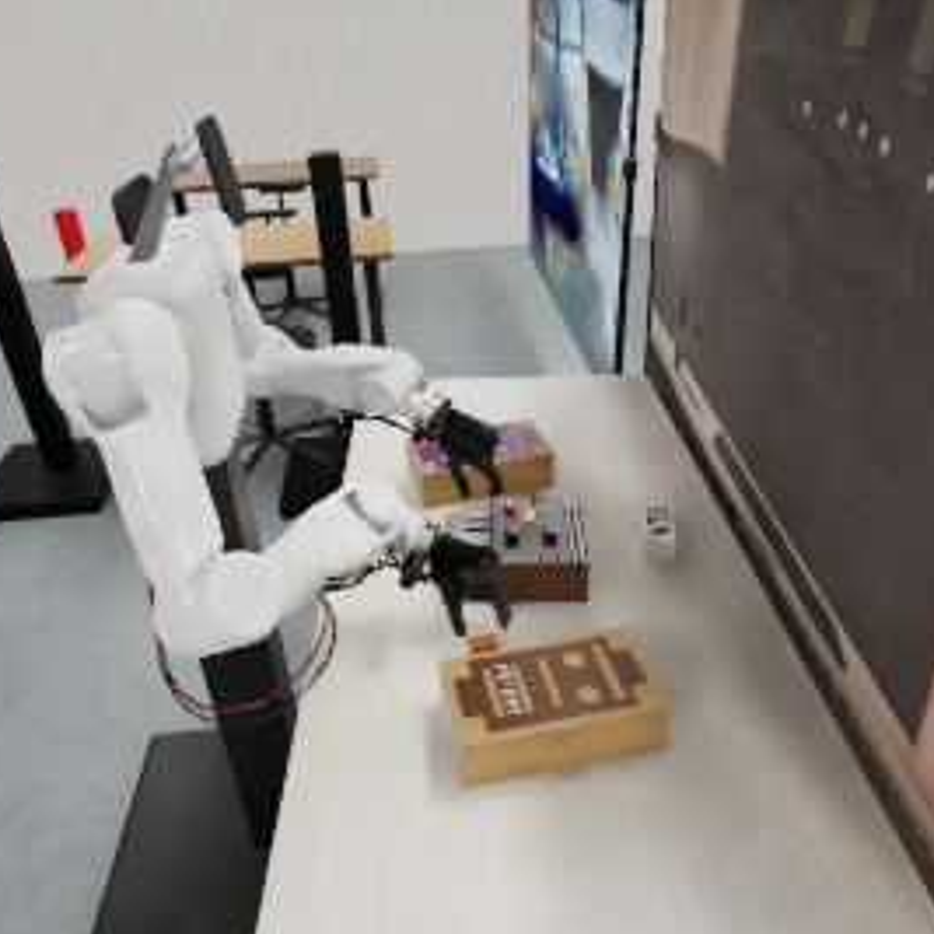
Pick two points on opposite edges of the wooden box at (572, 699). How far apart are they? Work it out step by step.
Physical size ≈ 27.6 cm
Edge pixels: (448, 725), (657, 683)
Size in the image = sqrt((657 - 448)^2 + (725 - 683)^2) = 213 px
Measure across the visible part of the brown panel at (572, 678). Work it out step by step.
Physical size ≈ 24.5 cm
Edge pixels: (458, 701), (639, 666)
Size in the image = sqrt((639 - 458)^2 + (701 - 666)^2) = 184 px
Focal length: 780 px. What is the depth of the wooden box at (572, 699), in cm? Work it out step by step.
Depth = focal length * physical size / size in the image = 780 * 27.6 / 213 = 101.1 cm
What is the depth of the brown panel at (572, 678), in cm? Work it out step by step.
Depth = focal length * physical size / size in the image = 780 * 24.5 / 184 = 103.9 cm
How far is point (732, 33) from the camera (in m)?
1.376
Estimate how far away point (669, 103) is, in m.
1.753
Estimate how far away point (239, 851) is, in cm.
157.5
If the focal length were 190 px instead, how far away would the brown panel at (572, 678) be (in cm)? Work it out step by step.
Depth = focal length * physical size / size in the image = 190 * 24.5 / 184 = 25.3 cm
